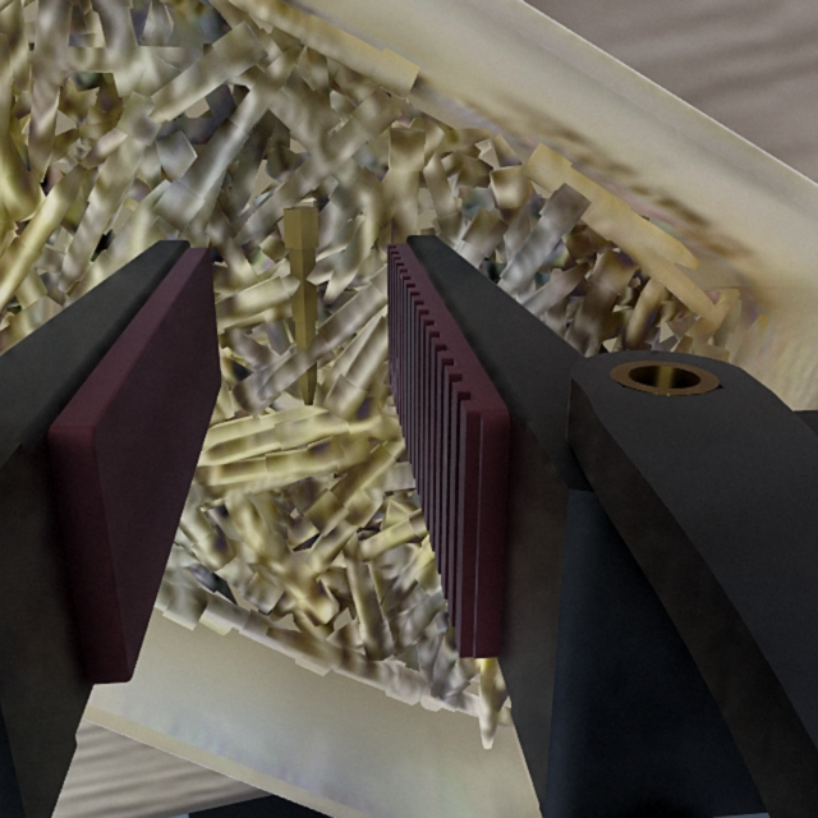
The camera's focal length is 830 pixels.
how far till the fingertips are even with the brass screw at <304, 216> Around 1.2 cm
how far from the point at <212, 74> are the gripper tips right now Around 3.9 cm
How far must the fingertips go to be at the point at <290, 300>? Around 1.5 cm
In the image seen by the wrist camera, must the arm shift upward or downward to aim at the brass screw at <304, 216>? Up
